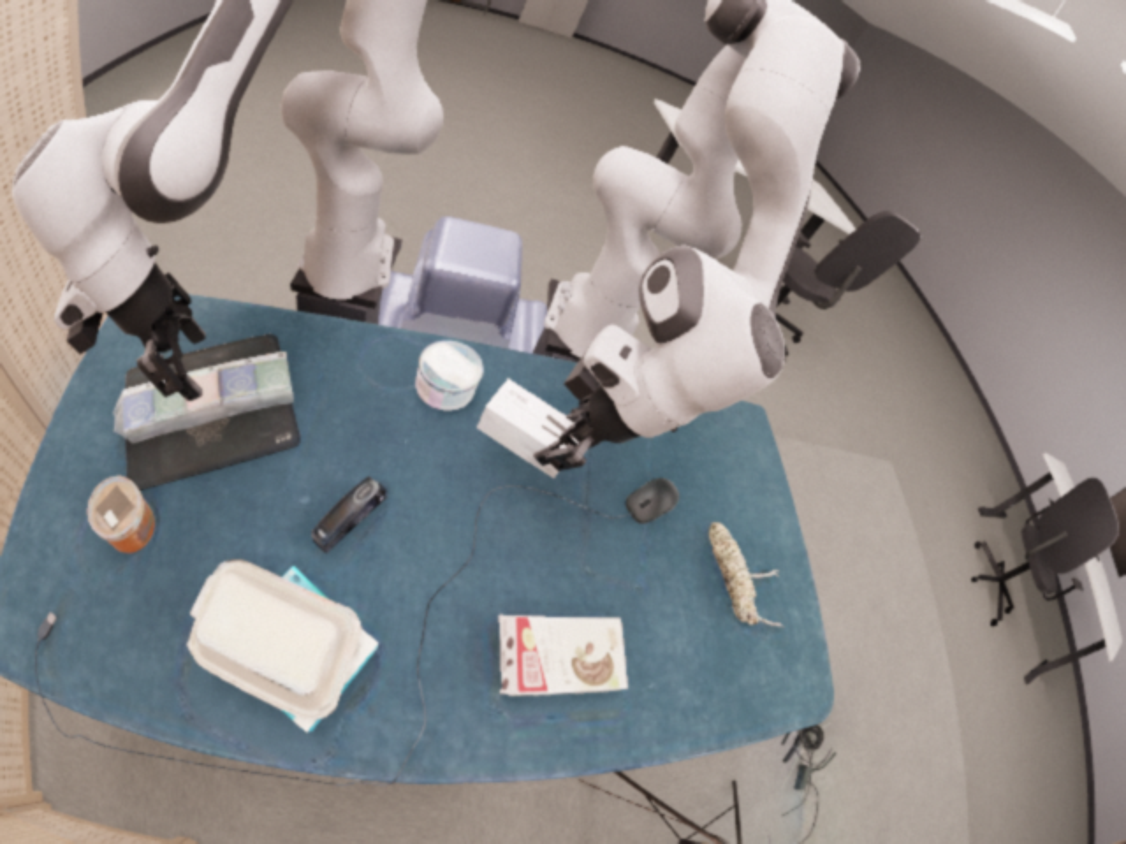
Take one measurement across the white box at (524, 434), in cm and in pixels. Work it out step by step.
Physical size ≈ 8.0 cm
Edge pixels: (513, 452), (545, 402)
Size in pixels = √((545 − 513)² + (452 − 402)²) = 59 px
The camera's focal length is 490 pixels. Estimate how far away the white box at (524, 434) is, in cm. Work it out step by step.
Distance from the camera = focal length × physical size ÷ size in pixels = 490 × 8.0 ÷ 59 = 66.4 cm
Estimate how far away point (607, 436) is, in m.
0.558
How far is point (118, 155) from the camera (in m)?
0.222
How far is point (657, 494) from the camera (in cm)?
79.2
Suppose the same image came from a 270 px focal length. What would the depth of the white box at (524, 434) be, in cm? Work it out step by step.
Distance from the camera = focal length × physical size ÷ size in pixels = 270 × 8.0 ÷ 59 = 36.6 cm
